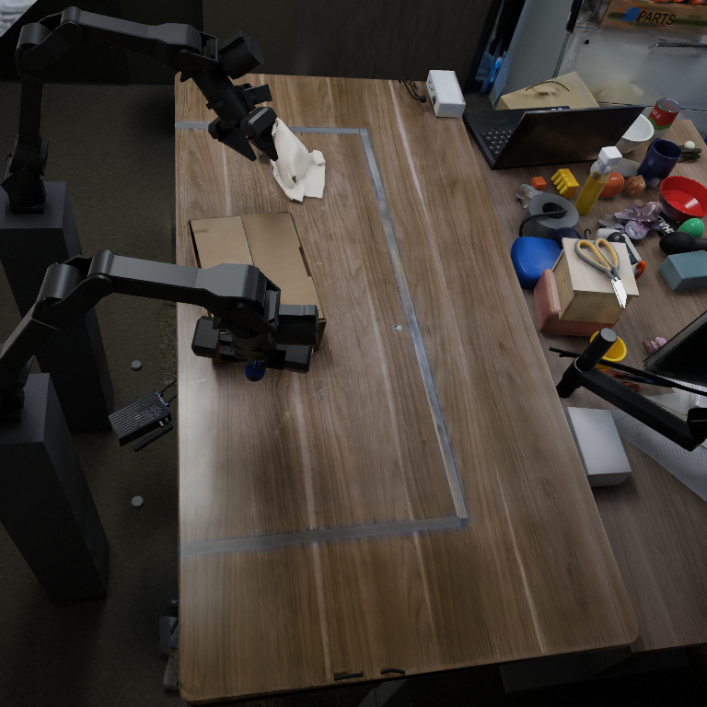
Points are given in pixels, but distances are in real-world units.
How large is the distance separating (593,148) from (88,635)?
184.1cm

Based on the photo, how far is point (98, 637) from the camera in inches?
74.72

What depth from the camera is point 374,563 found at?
3.986 feet

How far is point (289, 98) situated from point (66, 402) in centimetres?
103.3

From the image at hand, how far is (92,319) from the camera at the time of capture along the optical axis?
191.4cm

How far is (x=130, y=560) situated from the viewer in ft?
6.633

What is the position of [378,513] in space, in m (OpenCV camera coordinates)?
(0.043, 0.274, 1.267)

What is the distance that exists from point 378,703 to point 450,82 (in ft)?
4.964

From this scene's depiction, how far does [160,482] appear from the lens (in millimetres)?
2162

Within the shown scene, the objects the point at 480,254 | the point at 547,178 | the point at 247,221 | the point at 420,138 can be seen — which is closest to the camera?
the point at 247,221

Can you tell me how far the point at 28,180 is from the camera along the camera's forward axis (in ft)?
4.769

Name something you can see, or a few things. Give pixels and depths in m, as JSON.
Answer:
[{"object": "black laptop", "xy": [530, 143], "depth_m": 1.885}, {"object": "off-white cloth", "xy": [299, 175], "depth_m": 1.695}, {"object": "navy mug", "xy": [658, 162], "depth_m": 1.941}, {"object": "grey tape roll", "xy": [544, 210], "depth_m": 1.859}, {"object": "scissors", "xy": [617, 283], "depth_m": 1.524}, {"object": "wooden box", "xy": [582, 301], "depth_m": 1.548}]

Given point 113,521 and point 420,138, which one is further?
point 113,521

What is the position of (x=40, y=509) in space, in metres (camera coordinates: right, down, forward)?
(-0.623, 0.311, 1.471)

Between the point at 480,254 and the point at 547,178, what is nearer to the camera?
the point at 480,254

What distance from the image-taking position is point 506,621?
3.909ft

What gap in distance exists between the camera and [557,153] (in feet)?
6.431

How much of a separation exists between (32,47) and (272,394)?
0.718m
